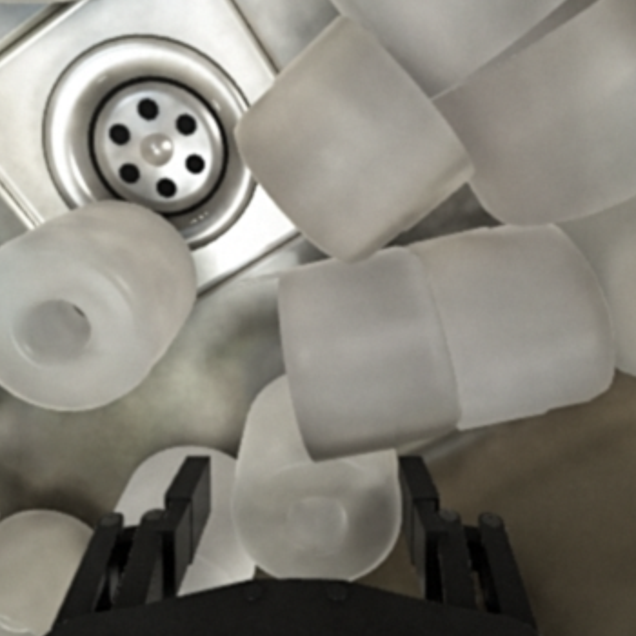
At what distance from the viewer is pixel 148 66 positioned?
13.2 cm

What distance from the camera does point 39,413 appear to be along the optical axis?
0.185m

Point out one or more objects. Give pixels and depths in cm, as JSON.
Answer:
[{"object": "white cap", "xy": [335, 168], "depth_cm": 9.6}]

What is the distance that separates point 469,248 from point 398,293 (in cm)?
2.4

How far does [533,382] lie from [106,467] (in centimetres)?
15.8

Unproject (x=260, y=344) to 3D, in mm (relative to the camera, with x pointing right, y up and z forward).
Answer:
(-20, -6, 171)

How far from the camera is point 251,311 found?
0.165 metres

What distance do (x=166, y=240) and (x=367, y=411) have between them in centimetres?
7.8

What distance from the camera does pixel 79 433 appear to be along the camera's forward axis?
7.42 inches

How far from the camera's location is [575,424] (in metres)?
0.168

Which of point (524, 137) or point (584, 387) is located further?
point (584, 387)

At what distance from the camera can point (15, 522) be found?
0.197m

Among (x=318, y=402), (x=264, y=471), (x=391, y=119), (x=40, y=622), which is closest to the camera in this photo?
(x=391, y=119)

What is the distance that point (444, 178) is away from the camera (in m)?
0.102

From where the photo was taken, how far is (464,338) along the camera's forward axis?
0.115 meters

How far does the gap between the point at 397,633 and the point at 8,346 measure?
0.359ft

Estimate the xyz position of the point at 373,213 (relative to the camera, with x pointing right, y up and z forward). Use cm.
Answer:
(1.3, 2.5, 10.3)

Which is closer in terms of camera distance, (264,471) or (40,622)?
(264,471)
